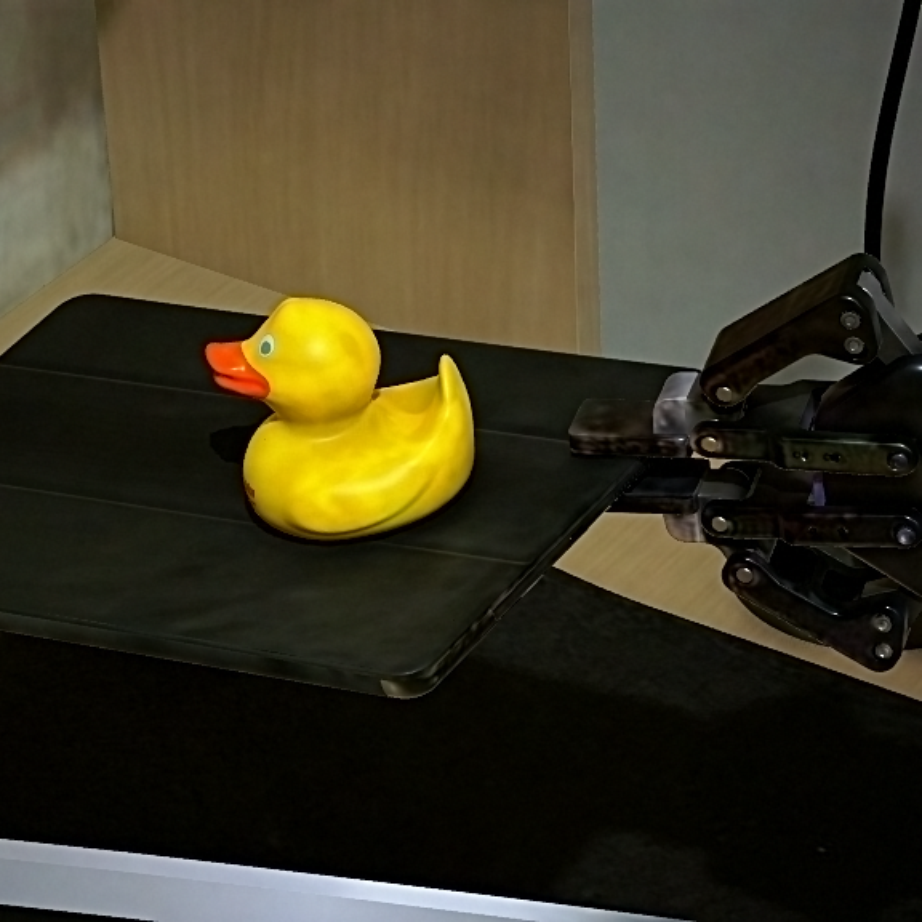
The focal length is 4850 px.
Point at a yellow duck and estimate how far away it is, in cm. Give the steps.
Position in the image: (317, 386)
Edge pixels: (314, 299), (383, 531)
Size in pixels = sqrt((383 - 314)^2 + (531 - 299)^2) = 242 px
Physical size: about 7.1 cm
Distance from the camera = focal length * physical size / size in pixels = 4850 * 7.1 / 242 = 142.3 cm
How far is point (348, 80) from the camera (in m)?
2.041
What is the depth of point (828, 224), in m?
2.403
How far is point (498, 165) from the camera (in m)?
2.013
